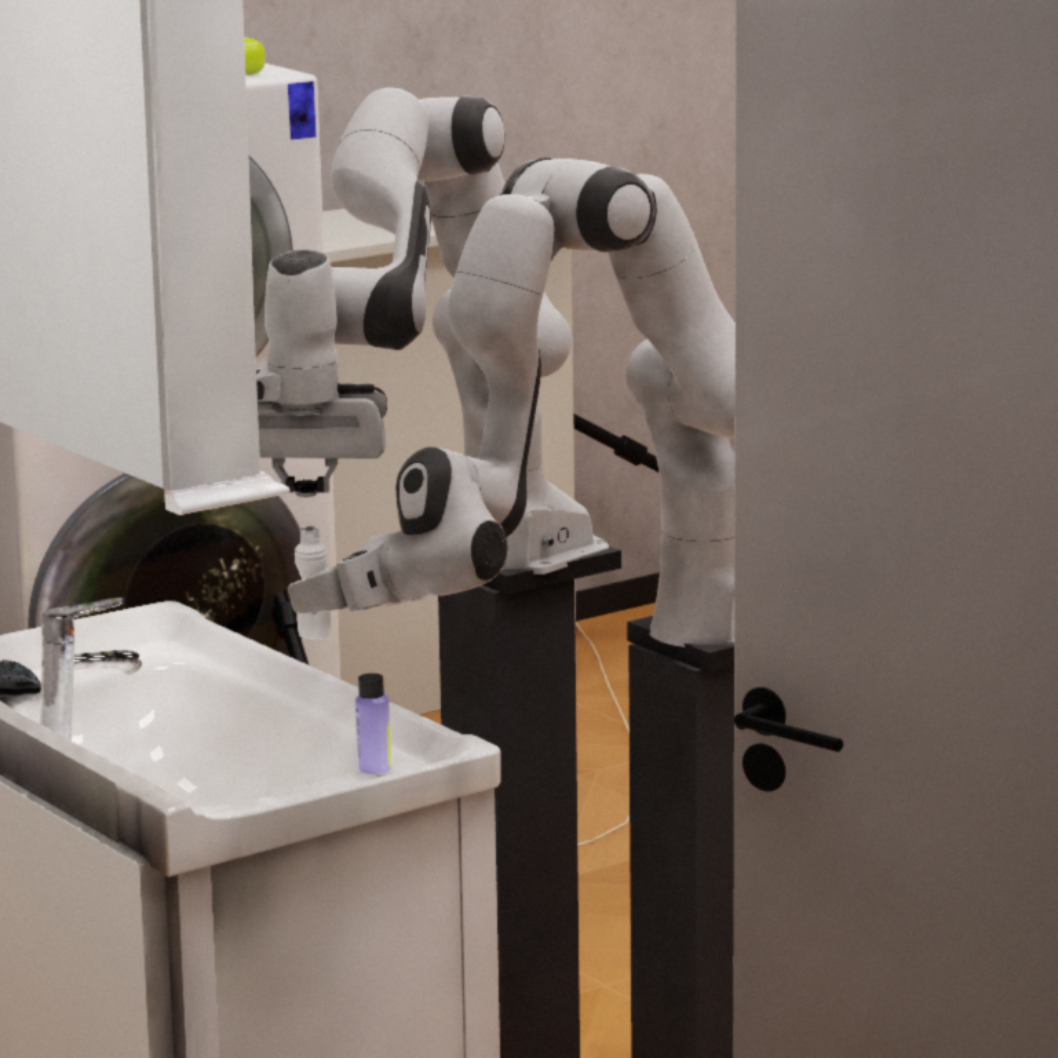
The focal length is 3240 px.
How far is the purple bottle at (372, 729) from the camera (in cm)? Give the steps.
Actual size: about 9.6 cm
Edge pixels: (371, 698), (375, 774)
Size in pixels = sqrt((375 - 371)^2 + (774 - 698)^2) = 76 px
Depth = focal length * actual size / size in pixels = 3240 * 9.6 / 76 = 409.3 cm
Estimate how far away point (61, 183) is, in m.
3.60
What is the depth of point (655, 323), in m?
4.08
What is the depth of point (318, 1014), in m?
3.89
